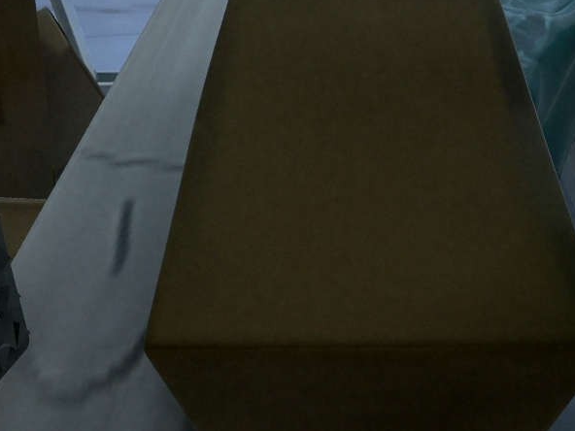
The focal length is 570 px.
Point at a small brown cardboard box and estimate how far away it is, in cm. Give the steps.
Location: (347, 279)
Opposite edges: (170, 226), (574, 226)
Span in the image = 574 - 170 = 404 px
Actual span ≈ 5.4 cm
Depth = focal length * actual span / span in the image = 570 * 5.4 / 404 = 7.6 cm
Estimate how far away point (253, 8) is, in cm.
11.1
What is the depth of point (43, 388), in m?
0.105
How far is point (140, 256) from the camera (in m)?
0.128
